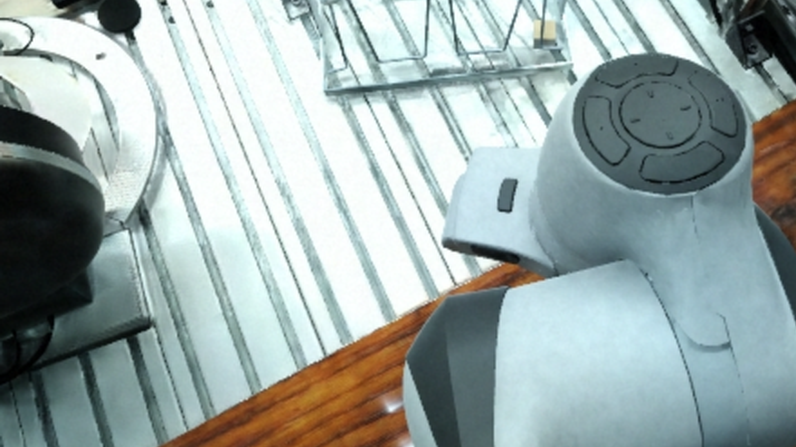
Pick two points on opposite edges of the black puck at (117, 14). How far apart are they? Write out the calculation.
True span ~ 4.2 cm
Endpoints: (97, 14), (140, 14)
Span in the image = 140 - 97 = 43 px
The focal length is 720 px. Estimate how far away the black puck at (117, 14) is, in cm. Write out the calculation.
Depth = focal length * true span / span in the image = 720 * 4.2 / 43 = 70.3 cm
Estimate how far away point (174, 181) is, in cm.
64.8
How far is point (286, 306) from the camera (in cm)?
60.5
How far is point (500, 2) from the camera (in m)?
0.705
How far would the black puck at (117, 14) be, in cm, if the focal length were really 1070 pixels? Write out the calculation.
Depth = focal length * true span / span in the image = 1070 * 4.2 / 43 = 104.5 cm
